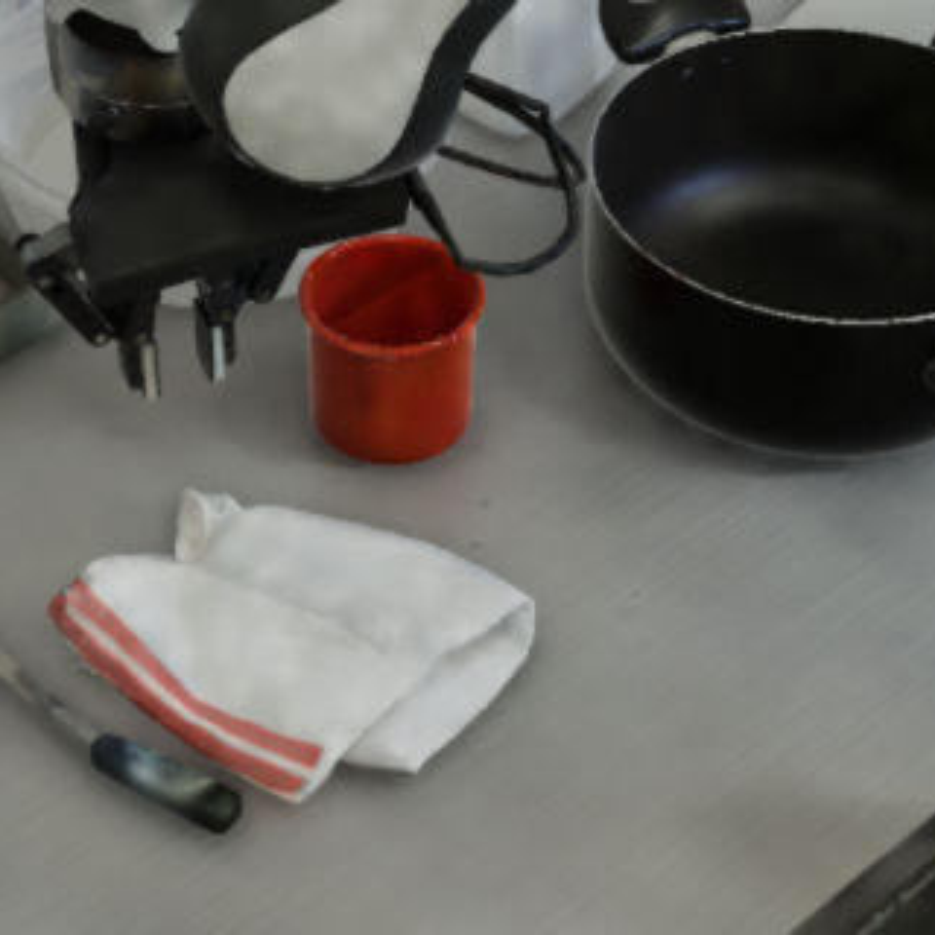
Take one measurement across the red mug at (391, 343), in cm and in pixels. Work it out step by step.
Physical size ≈ 11.4 cm
Opposite edges: (391, 233), (391, 464)
Size in the image = 464 - 233 = 231 px
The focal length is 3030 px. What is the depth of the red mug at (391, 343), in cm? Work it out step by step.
Depth = focal length * physical size / size in the image = 3030 * 11.4 / 231 = 149.5 cm
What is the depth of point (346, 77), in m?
1.051
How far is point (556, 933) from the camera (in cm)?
127.4
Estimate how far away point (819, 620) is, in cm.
141.6
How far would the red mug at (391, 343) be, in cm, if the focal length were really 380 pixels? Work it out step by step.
Depth = focal length * physical size / size in the image = 380 * 11.4 / 231 = 18.8 cm
